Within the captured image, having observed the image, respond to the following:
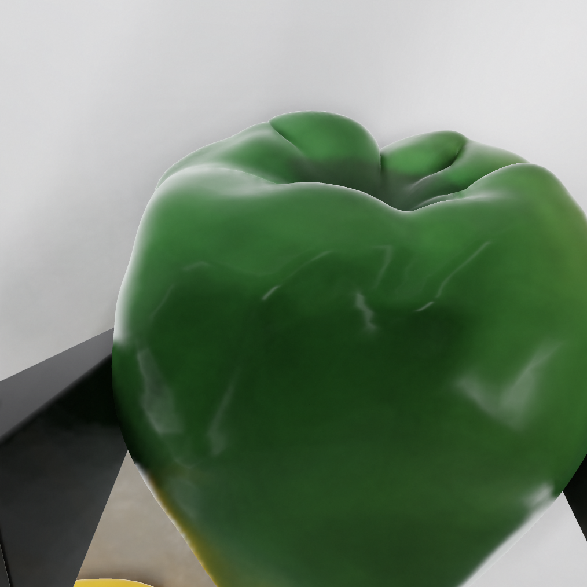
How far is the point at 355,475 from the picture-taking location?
7.1 cm

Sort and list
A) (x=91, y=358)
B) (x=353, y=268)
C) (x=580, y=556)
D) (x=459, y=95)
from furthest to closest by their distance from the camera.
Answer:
(x=580, y=556)
(x=459, y=95)
(x=91, y=358)
(x=353, y=268)

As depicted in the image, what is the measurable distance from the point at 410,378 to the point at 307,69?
10.0 cm

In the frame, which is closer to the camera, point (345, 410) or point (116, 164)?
point (345, 410)

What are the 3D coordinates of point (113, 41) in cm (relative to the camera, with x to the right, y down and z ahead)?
(-4.6, -6.5, 14.5)

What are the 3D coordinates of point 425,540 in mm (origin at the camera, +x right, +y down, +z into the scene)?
(18, 33, 75)

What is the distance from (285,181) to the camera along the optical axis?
9.3cm

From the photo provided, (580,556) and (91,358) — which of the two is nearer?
(91,358)

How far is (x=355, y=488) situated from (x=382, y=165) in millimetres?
59

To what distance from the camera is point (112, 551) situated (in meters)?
0.188

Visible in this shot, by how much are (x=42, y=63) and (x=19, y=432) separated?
118 mm

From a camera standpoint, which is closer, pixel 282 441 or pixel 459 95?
pixel 282 441

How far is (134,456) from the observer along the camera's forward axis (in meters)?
0.081

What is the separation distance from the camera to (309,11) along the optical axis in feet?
0.449

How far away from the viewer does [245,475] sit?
0.230 ft

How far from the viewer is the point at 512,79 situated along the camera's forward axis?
135mm

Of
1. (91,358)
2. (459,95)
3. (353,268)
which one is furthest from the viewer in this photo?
(459,95)

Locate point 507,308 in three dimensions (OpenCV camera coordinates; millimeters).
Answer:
(24, 2, 63)

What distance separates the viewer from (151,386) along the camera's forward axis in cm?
6.9

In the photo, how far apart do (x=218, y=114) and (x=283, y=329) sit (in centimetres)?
10.0

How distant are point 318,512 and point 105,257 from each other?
111 mm

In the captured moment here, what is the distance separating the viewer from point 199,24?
141 mm
